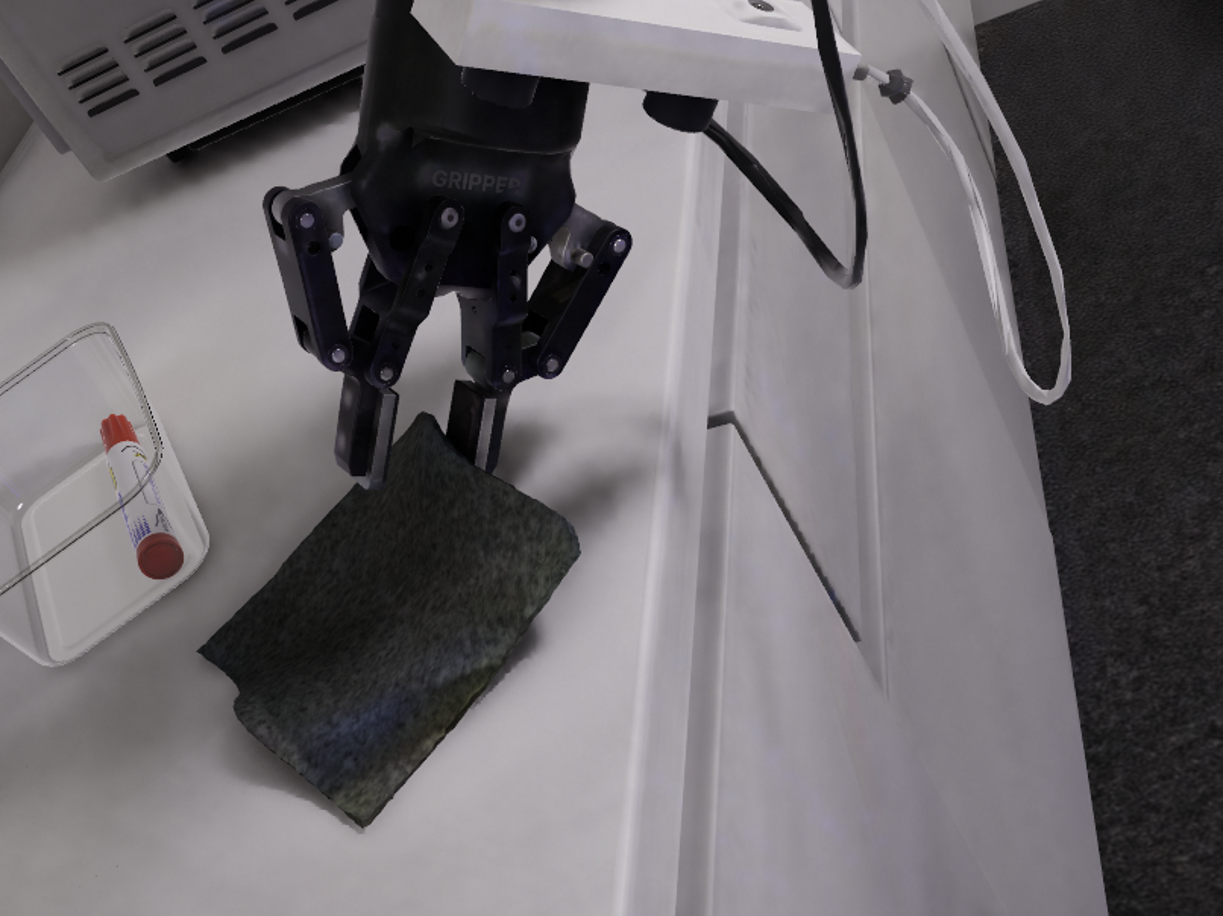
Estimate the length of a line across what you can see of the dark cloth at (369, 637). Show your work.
Actual span ≈ 12.2 cm
Edges: (271, 750), (505, 482)
Span in the image = sqrt((505 - 271)^2 + (750 - 482)^2) = 356 px
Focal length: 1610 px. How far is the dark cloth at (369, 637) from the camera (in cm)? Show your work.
Depth = focal length * actual span / span in the image = 1610 * 12.2 / 356 = 55.2 cm
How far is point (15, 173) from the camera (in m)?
1.206
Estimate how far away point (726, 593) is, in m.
0.604
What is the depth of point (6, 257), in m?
1.085
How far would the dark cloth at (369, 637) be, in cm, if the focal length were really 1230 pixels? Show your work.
Depth = focal length * actual span / span in the image = 1230 * 12.2 / 356 = 42.2 cm
